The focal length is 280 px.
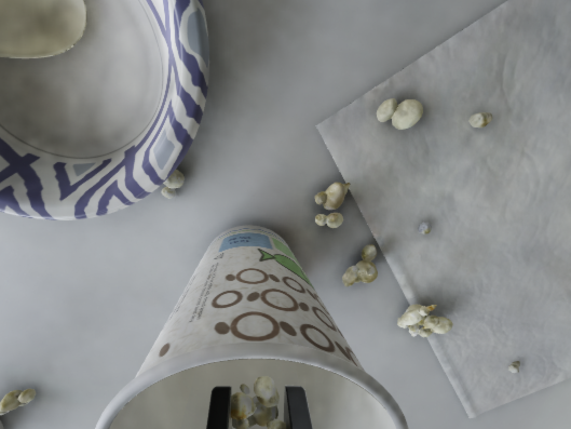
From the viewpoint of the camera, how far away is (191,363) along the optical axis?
0.062 metres

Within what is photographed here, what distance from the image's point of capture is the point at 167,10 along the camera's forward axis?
107 millimetres

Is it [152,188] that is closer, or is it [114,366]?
[152,188]

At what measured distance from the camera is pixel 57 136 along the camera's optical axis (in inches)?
5.48

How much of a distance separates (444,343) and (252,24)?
24.9 cm

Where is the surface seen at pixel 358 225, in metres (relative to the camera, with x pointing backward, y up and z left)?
(-0.185, -0.007, -0.044)

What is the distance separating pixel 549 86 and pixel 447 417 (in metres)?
0.257

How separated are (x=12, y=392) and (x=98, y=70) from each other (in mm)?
240

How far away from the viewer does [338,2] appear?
0.141 meters

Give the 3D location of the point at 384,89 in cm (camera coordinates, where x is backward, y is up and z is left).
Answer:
(-15.7, 6.8, -5.1)

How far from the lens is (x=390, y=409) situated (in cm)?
7.5

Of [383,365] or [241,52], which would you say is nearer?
[241,52]

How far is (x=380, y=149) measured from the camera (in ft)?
0.551

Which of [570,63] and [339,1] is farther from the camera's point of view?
[570,63]

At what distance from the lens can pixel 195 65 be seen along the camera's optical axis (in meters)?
0.109

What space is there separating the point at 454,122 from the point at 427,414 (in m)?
0.237

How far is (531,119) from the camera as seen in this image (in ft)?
0.575
